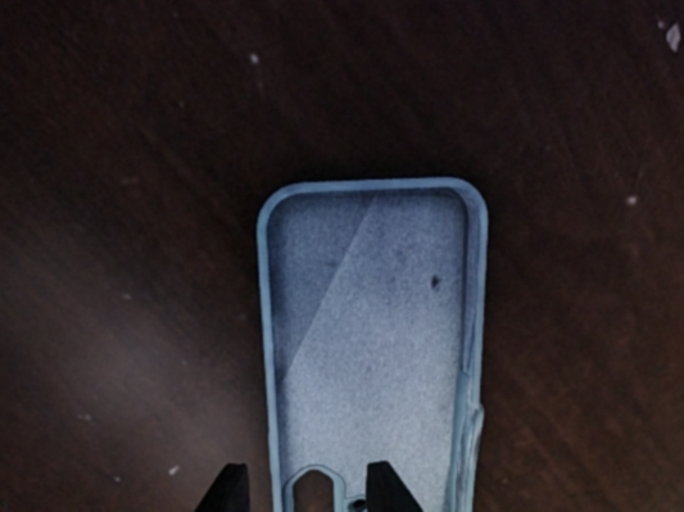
gripper translation to the light blue phone case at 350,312 - right 2 centimeters, then up 2 centimeters, then forward 5 centimeters
remaining stroke from fingertips to point 395,326 - 5 centimeters
distance camera to point 273,218 - 12 centimeters
wrist-cam TCP alignment to point 273,218 - left 1 centimeter, then up 5 centimeters
point 395,326 left/right of gripper - right
